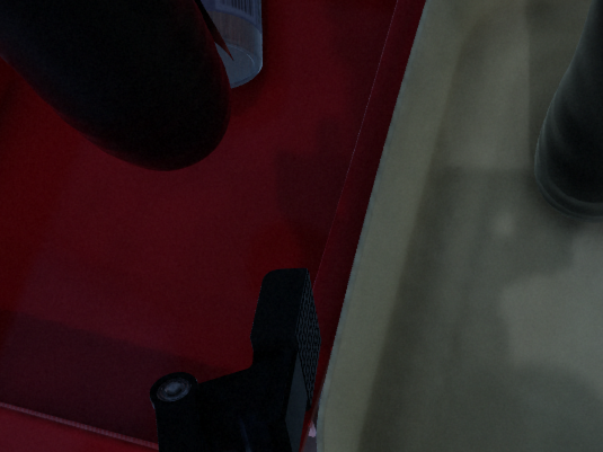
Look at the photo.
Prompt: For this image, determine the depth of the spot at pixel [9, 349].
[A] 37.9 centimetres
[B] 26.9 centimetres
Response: A

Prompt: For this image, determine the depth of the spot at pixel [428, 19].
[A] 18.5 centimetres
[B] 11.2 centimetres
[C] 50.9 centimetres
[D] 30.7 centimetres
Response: D

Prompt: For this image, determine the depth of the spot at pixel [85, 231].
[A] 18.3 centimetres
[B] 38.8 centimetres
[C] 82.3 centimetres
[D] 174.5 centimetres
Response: B

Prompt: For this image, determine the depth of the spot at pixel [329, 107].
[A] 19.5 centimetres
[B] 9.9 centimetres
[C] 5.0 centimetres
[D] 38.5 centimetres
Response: D

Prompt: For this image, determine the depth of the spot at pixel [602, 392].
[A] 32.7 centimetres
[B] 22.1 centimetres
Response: A

